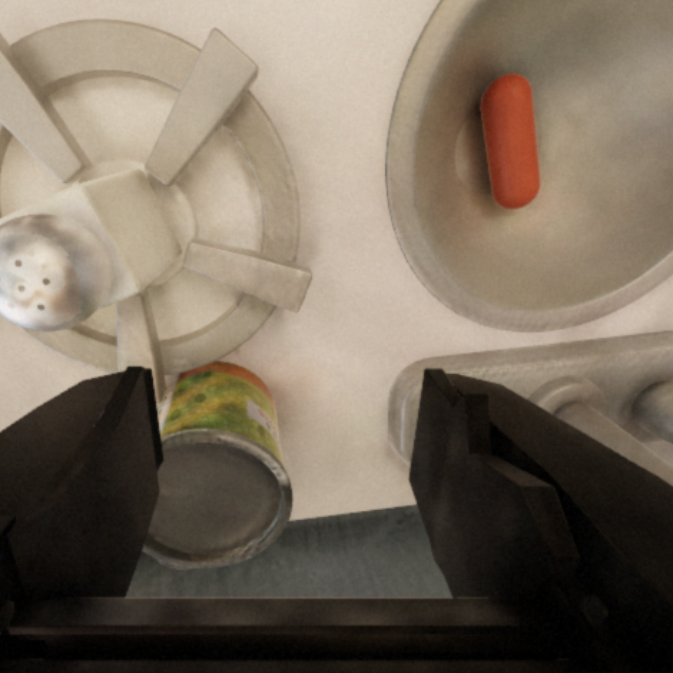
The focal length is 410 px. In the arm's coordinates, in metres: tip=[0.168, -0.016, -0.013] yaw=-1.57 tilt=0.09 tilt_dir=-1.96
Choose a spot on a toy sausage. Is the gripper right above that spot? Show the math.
Toy sausage: pixel (504, 98)
Where the gripper would land: (265, 292)
Offset right in the image ~ 0.114 m
Offset up in the image ~ 0.072 m
Image right, in the arm's axes = (cos(yaw), sin(yaw)) = (cos(-1.57), sin(-1.57)) = (0.001, -1.000)
Image up, in the arm's axes = (-sin(yaw), cos(yaw)) = (1.000, 0.001)
Move = offset right * image right + offset up * image up = 0.114 * (0.001, -1.000) + 0.072 * (1.000, 0.001) = (0.072, -0.114) m
Goal = tip + move = (0.168, -0.016) + (0.072, -0.114) = (0.240, -0.130) m
Distance to move = sqrt(0.072**2 + (-0.114)**2) = 0.135 m
Lined up (within 0.02 m)? 0.135 >= 0.02, so no
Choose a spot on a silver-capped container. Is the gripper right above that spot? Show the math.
Silver-capped container: pixel (57, 241)
Where the gripper would land: (265, 292)
Offset right in the image ~ -0.045 m
Offset up in the image ~ 0.030 m
Image right, in the arm's axes = (cos(yaw), sin(yaw)) = (cos(-1.57), sin(-1.57)) = (0.001, -1.000)
Image up, in the arm's axes = (-sin(yaw), cos(yaw)) = (1.000, 0.001)
Move = offset right * image right + offset up * image up = -0.045 * (0.001, -1.000) + 0.030 * (1.000, 0.001) = (0.030, 0.045) m
Goal = tip + move = (0.168, -0.016) + (0.030, 0.045) = (0.198, 0.029) m
Distance to move = sqrt(0.030**2 + 0.045**2) = 0.054 m
Lined up (within 0.02 m)? 0.054 >= 0.02, so no
